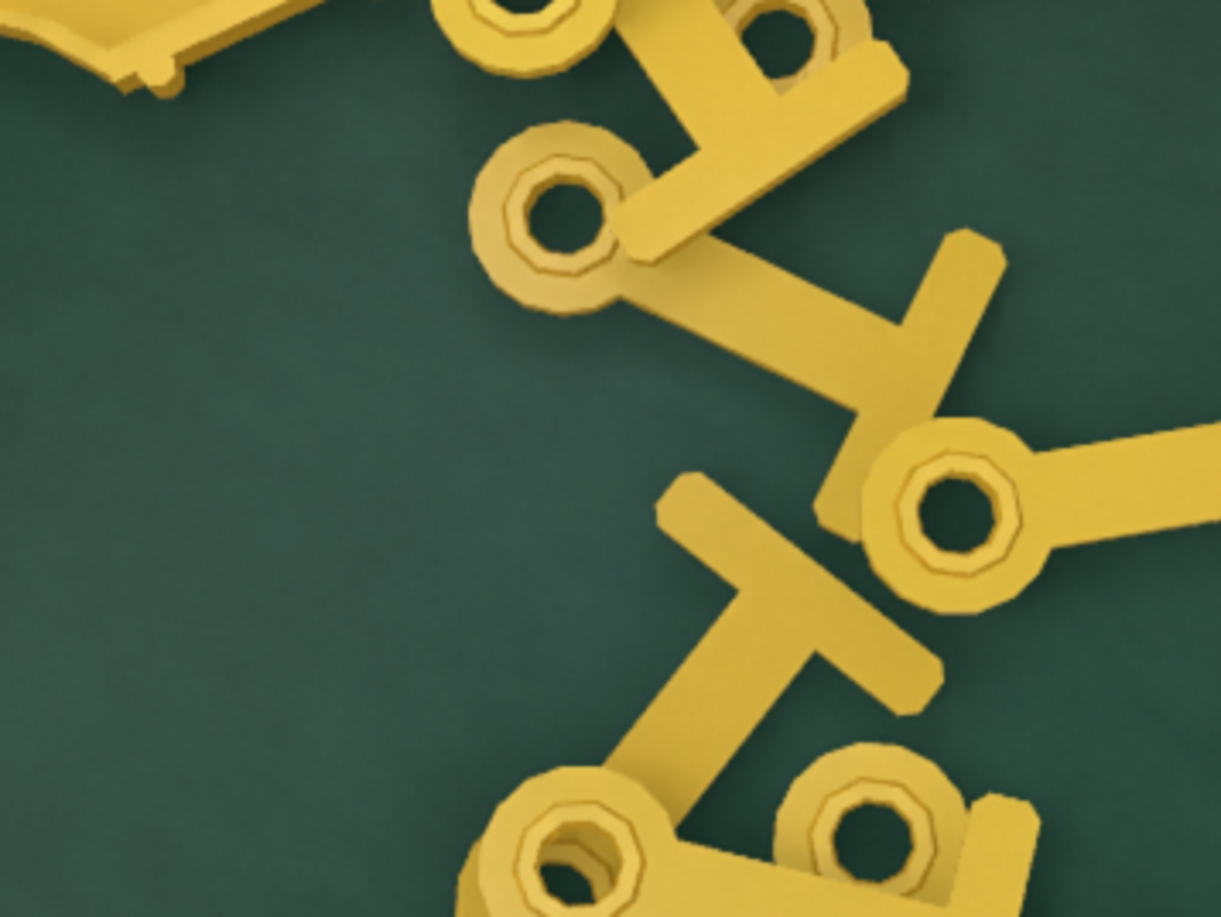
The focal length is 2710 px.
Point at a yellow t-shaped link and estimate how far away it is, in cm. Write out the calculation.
Location: (925, 360)
Opposite edges: (481, 171), (940, 400)
Apparent size = √((940 − 481)² + (400 − 171)²) = 513 px
Physical size ≈ 5.4 cm
Depth = focal length × physical size ÷ apparent size = 2710 × 5.4 ÷ 513 = 28.5 cm
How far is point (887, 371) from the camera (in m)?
0.281
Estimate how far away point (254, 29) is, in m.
0.287
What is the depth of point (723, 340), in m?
0.281
